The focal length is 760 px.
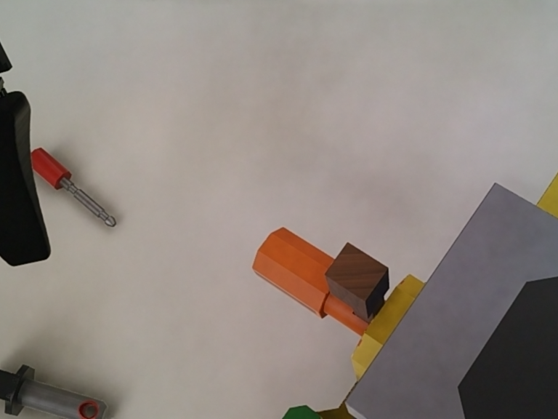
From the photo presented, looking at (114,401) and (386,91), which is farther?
(386,91)

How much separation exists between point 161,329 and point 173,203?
74mm

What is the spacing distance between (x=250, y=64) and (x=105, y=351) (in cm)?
19.4

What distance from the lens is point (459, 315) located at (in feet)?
0.595

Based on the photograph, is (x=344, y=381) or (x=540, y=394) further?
(x=344, y=381)

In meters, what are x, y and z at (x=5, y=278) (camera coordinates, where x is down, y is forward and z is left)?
(0.040, 0.439, 0.160)

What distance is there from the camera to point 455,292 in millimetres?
183

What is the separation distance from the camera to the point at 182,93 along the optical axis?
470 mm

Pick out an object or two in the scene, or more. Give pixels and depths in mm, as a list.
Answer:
- red gray rod [51,170]: 445 mm

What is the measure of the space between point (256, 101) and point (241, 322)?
13.6cm

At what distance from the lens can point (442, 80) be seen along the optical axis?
1.490 feet

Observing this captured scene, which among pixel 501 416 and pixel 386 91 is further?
pixel 386 91

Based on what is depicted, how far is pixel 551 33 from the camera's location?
0.458 meters

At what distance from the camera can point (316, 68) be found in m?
0.466

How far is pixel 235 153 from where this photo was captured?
452 mm

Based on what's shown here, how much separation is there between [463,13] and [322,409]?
0.251 metres

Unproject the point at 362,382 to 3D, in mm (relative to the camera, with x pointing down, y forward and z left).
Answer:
(40, 179, -20)

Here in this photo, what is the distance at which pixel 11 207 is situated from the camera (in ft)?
1.061
